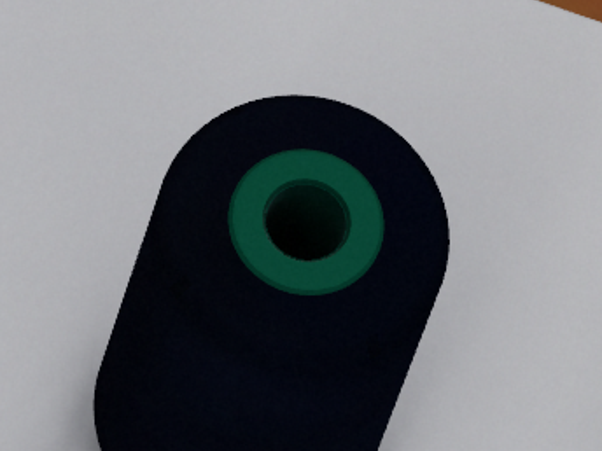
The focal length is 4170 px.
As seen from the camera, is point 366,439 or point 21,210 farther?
point 21,210

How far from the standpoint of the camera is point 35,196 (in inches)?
35.42

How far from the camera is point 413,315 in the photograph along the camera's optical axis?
2.553 feet

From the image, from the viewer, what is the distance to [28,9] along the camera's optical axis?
91.6 cm

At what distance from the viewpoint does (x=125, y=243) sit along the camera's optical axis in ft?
2.947

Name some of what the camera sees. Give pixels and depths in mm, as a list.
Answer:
- dark navy thread cone (254, 378): 780 mm

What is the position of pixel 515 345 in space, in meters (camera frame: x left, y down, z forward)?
(-0.046, 0.026, 0.902)

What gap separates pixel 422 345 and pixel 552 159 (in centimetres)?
5.4

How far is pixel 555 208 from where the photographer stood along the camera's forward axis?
0.915 meters

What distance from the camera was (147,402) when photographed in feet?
2.699

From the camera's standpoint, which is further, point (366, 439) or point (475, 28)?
point (475, 28)

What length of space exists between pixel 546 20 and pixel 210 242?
0.179 meters

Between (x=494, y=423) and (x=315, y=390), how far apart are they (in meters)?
0.118

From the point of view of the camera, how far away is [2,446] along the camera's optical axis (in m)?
0.878

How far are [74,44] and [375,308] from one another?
16.2 cm

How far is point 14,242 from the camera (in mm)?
895

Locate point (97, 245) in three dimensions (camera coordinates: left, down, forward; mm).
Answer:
(44, 4, 897)

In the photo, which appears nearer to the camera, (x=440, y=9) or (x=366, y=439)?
(x=366, y=439)
